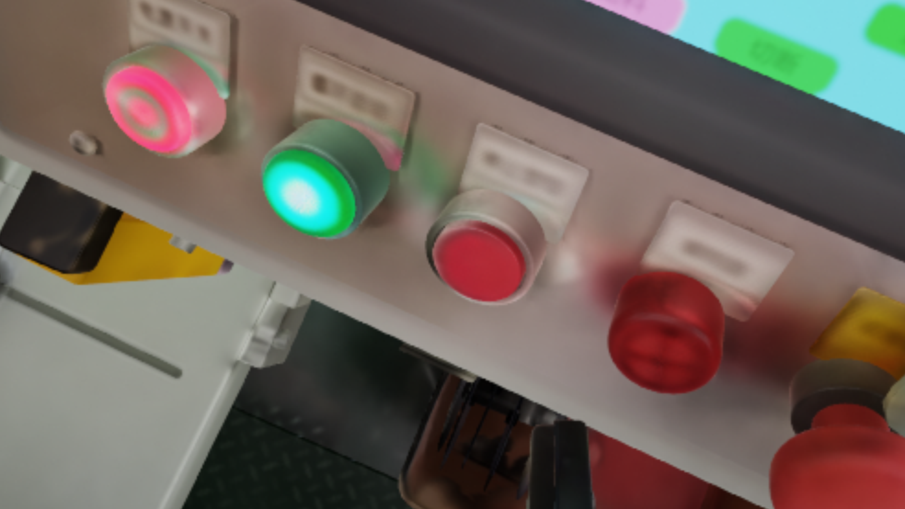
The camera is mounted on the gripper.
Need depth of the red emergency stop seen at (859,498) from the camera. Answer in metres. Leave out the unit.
0.143

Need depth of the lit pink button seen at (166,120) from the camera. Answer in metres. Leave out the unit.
0.177

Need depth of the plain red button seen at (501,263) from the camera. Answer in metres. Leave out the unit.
0.168

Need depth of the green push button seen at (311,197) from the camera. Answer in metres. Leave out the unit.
0.170

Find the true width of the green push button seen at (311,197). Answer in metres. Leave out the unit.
0.025

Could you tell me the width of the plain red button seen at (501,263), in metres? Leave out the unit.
0.024

